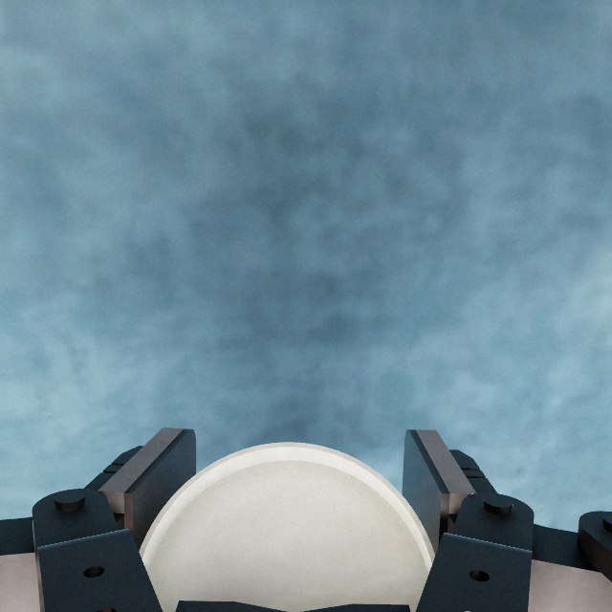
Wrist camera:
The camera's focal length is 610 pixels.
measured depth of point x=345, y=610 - 8 cm
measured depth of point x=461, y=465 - 14 cm
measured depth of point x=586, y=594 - 10 cm
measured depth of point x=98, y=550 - 8 cm
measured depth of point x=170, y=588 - 11 cm
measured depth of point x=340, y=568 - 11 cm
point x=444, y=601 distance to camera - 7 cm
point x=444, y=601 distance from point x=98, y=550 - 4 cm
